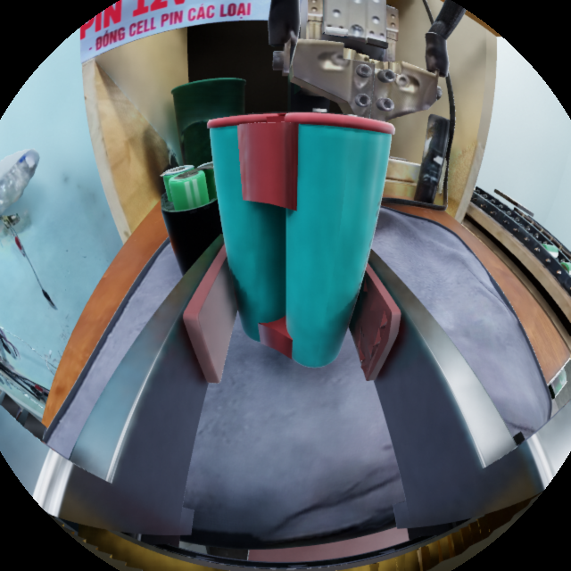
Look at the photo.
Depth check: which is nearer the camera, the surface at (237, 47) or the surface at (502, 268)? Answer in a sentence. For the surface at (237, 47) versus the surface at (502, 268), closer to the camera is the surface at (502, 268).
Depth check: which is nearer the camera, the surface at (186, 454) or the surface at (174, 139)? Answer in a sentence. For the surface at (186, 454) versus the surface at (174, 139), closer to the camera is the surface at (186, 454).
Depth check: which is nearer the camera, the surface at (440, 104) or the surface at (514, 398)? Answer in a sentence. For the surface at (440, 104) versus the surface at (514, 398), closer to the camera is the surface at (514, 398).
